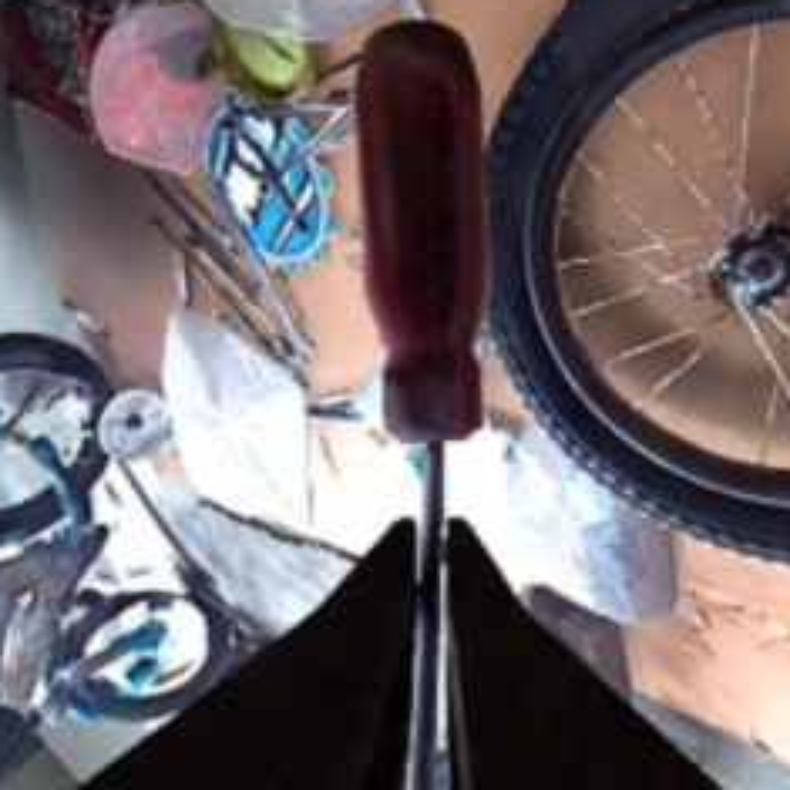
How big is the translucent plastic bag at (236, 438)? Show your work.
Physical size ≈ 29.3 cm
Edges: (232, 322), (240, 513)
Apparent size = sqrt((240 - 232)^2 + (513 - 322)^2) = 191 px
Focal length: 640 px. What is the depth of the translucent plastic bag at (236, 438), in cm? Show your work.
Depth = focal length * physical size / apparent size = 640 * 29.3 / 191 = 98.2 cm
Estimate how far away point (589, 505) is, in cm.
61.1
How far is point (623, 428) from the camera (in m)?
0.501
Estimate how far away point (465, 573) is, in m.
0.073
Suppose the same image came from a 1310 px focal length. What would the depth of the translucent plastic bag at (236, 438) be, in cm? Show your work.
Depth = focal length * physical size / apparent size = 1310 * 29.3 / 191 = 201.0 cm
